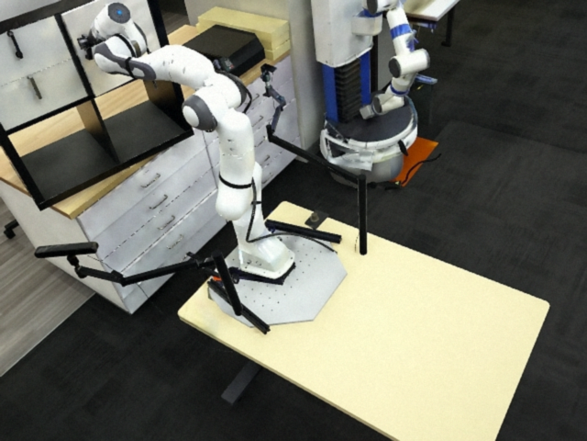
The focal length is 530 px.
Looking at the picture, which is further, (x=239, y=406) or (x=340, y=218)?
(x=340, y=218)

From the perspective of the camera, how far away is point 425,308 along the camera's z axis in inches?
72.87

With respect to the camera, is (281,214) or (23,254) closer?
(281,214)

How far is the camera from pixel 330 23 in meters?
2.838

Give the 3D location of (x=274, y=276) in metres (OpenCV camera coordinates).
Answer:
(-0.069, 0.204, 1.948)

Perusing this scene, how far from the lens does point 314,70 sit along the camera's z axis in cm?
332.8

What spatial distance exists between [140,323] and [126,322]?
8.5cm

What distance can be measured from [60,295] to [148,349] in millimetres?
720

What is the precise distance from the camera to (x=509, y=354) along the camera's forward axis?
168.8 cm

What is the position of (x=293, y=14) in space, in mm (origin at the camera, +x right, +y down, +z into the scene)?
(3, -1153, 2972)

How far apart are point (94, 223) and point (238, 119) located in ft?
3.541

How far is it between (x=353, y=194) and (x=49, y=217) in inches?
69.66

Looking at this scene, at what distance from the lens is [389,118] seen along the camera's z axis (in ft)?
10.864

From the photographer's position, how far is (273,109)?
3.137 meters

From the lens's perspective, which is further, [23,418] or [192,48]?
[192,48]

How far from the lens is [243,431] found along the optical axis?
235.2 cm

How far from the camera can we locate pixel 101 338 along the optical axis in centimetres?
280.6
